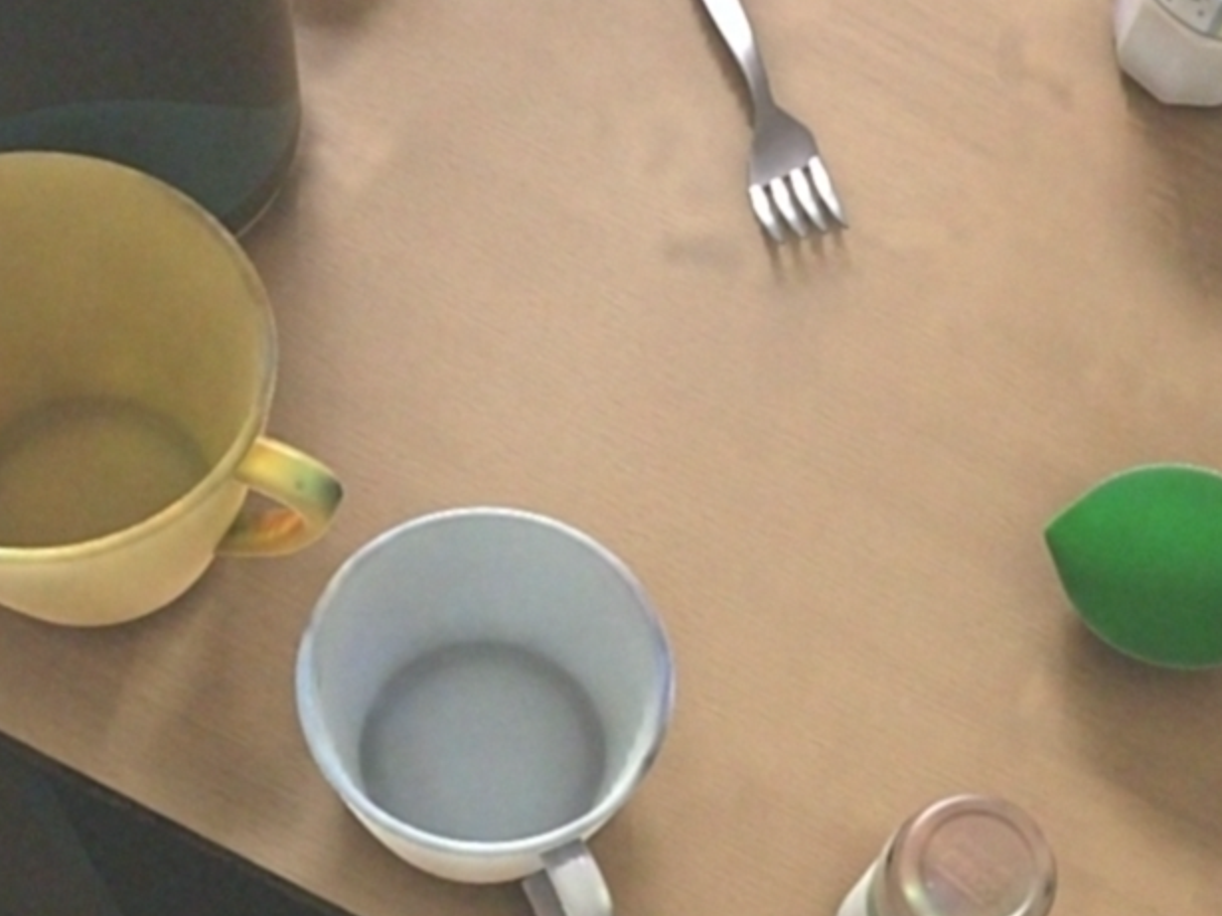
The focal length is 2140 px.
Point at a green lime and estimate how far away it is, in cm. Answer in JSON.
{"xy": [1165, 583], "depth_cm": 69.4}
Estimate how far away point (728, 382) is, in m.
0.755
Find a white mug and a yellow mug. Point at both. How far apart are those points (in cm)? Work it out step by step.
White mug: at (507, 750), depth ≈ 68.6 cm
Yellow mug: at (72, 289), depth ≈ 65.3 cm
Offset in the image plane ≈ 19.0 cm
Depth offset = 68.6 − 65.3 = 3.3 cm
Distance = √(offset in the image plane² + depth offset²) = √(19.0² + 3.3²) = 19.3 cm
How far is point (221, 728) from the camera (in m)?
0.676
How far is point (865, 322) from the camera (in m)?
0.775
